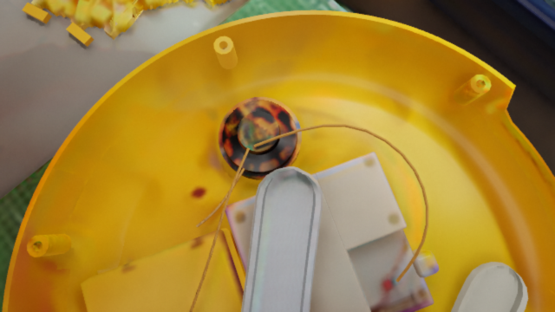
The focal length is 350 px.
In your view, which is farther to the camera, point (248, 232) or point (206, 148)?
point (206, 148)

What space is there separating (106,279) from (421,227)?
0.114 metres

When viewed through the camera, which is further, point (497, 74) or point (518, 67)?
point (518, 67)

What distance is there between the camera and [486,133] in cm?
13.2

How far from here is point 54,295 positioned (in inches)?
4.75

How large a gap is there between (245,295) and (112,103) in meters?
0.079

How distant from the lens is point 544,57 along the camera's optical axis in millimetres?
134

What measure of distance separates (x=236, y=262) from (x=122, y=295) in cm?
3.9

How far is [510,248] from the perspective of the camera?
13.0cm

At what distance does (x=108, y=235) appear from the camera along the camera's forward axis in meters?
0.132

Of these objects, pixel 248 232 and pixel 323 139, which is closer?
pixel 248 232

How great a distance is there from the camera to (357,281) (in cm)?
11.3

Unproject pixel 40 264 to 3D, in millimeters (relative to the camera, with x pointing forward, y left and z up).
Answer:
(118, 80, -37)

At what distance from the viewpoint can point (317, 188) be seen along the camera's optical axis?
0.103 meters

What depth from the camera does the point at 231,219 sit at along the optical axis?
117 millimetres

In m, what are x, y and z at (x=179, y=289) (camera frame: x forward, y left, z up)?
(0.117, 0.033, -0.045)
